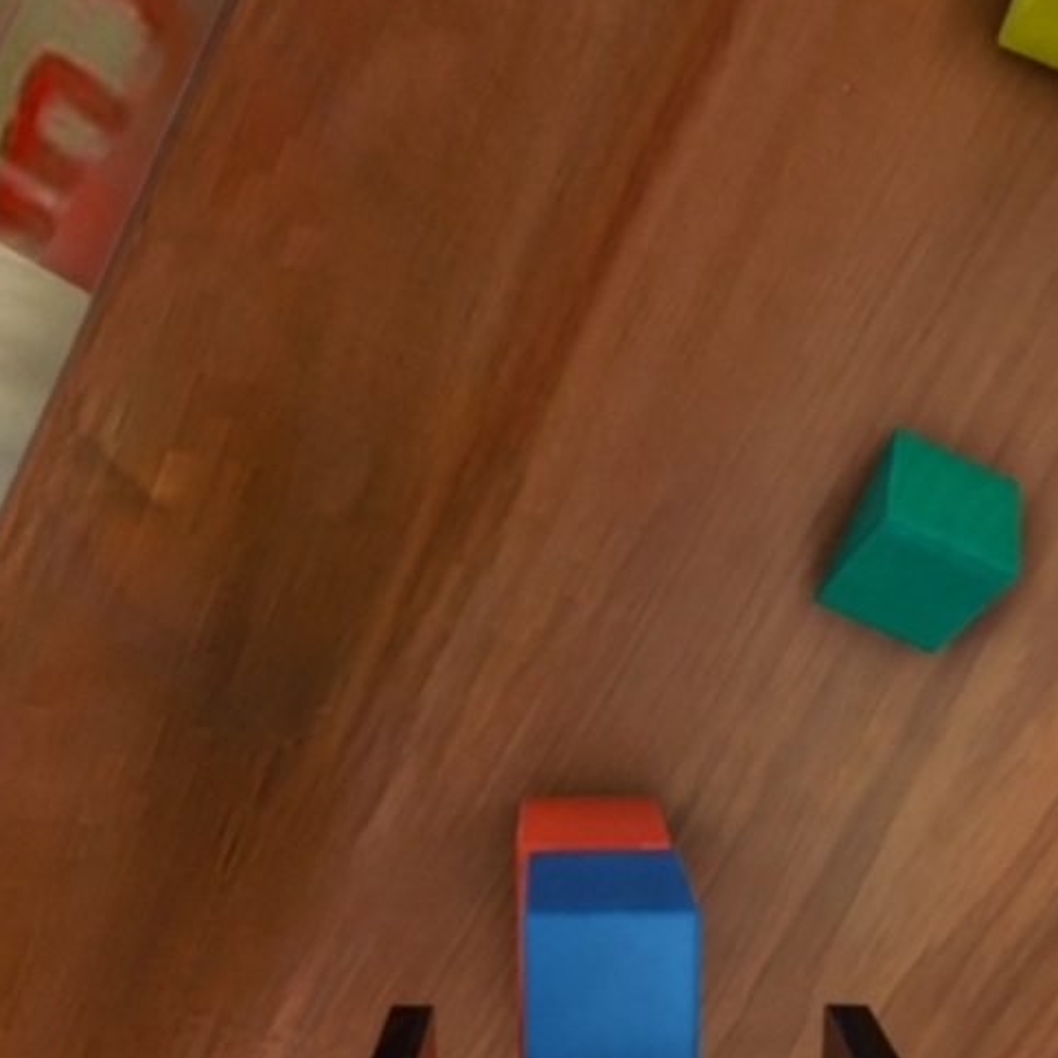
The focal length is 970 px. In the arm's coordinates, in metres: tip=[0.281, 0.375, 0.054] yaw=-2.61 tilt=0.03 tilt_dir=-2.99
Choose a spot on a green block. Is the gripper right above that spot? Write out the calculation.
Green block: pixel (912, 518)
Going straight down, the gripper lands at: (623, 999)
Offset right in the image ≈ 0.054 m
Offset up in the image ≈ 0.092 m
Image right, in the arm's axes = (cos(yaw), sin(yaw)) = (cos(-2.61), sin(-2.61)) = (-0.862, -0.507)
Image up, in the arm's axes = (-sin(yaw), cos(yaw)) = (0.507, -0.862)
Move = offset right · image right + offset up · image up = 0.054 · (-0.862, -0.507) + 0.092 · (0.507, -0.862) = (0.000, -0.107) m
Goal = tip + move = (0.281, 0.375) + (0.000, -0.107) = (0.281, 0.268) m
Distance to move = √(0.000² + (-0.107)²) = 0.107 m
Lined up (within 0.02 m)? 0.107 ≥ 0.02, so no
